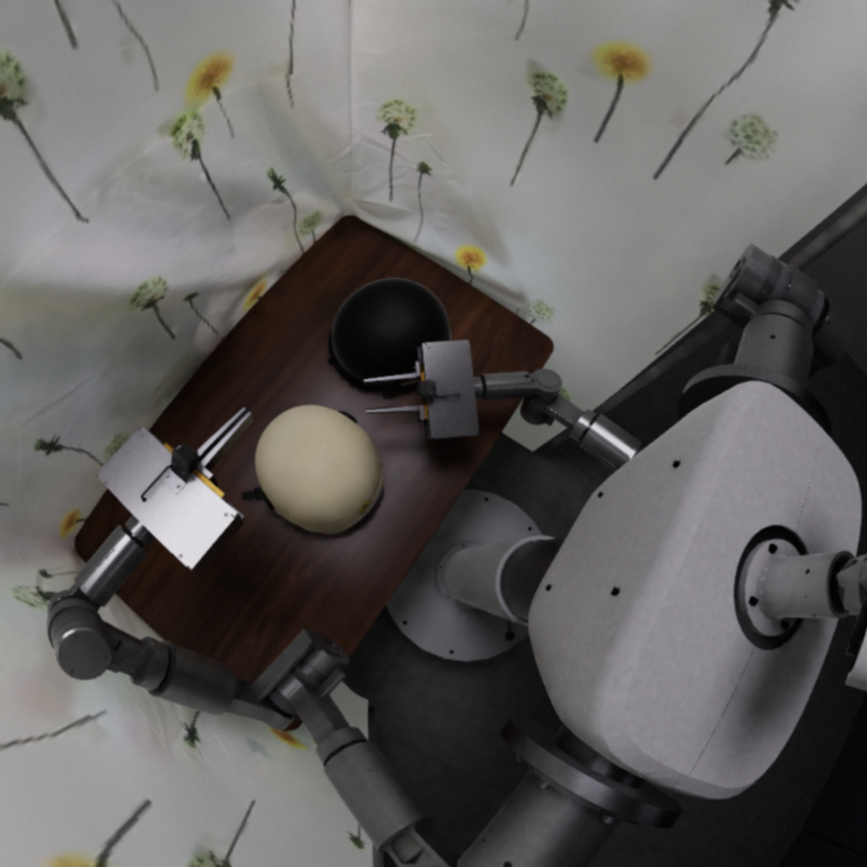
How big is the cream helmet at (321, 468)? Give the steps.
True span ≈ 23.6 cm
Endpoints: (259, 439), (379, 496)
Span in the image = √((379 − 259)² + (496 − 439)²) = 133 px
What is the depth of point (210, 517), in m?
0.469
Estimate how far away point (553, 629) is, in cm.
36.7
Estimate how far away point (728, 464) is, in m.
0.292
